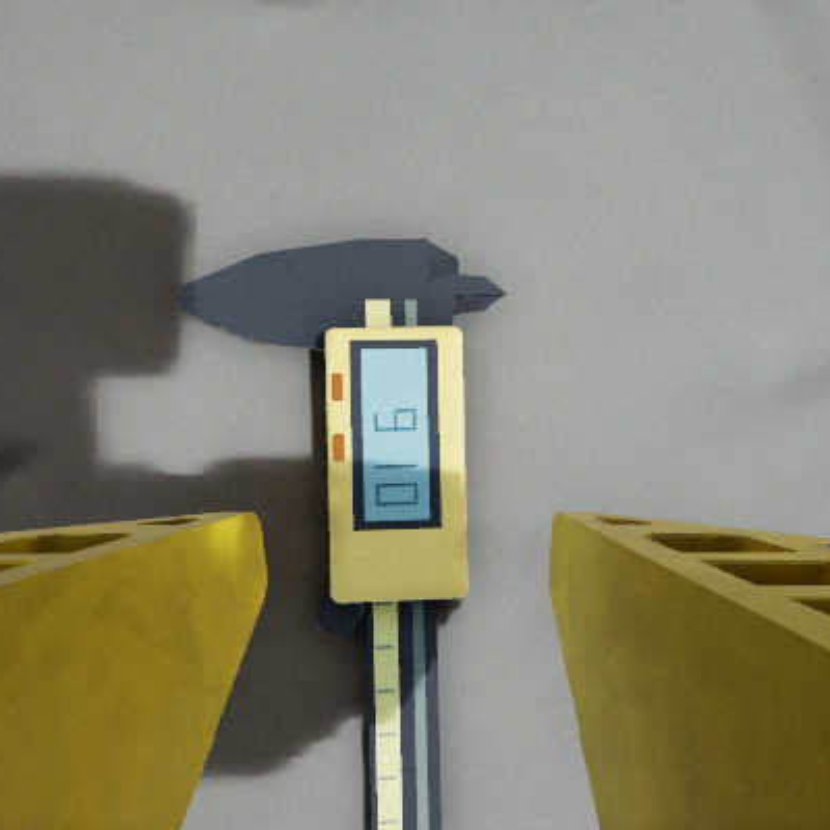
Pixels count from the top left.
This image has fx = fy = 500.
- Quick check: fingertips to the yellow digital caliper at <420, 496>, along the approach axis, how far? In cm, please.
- approx. 2.9 centimetres
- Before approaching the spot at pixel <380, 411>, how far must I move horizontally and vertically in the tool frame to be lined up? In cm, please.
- left: 0.8 centimetres, up: 1.2 centimetres
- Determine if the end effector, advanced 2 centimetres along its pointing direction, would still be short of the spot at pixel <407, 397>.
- yes
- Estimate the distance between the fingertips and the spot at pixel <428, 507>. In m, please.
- approx. 0.029 metres
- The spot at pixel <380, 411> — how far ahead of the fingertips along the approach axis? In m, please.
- approx. 0.034 metres
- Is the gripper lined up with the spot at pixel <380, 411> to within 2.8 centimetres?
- yes
